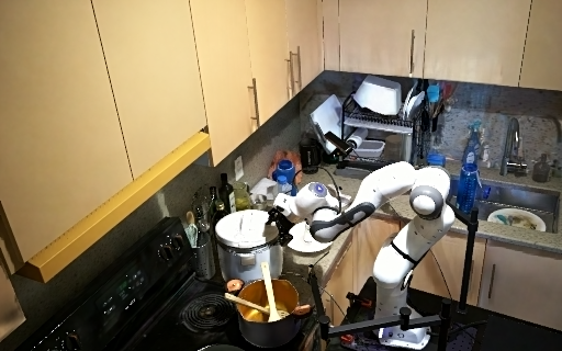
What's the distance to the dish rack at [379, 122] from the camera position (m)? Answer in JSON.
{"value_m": 2.97}
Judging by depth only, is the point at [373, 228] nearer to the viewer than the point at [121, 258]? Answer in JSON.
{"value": false}
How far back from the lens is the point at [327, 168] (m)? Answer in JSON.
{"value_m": 3.11}
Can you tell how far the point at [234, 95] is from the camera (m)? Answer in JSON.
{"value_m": 2.03}
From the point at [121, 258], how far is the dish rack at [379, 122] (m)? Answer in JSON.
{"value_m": 1.61}
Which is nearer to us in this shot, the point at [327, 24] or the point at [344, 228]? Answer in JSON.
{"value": "point at [344, 228]"}
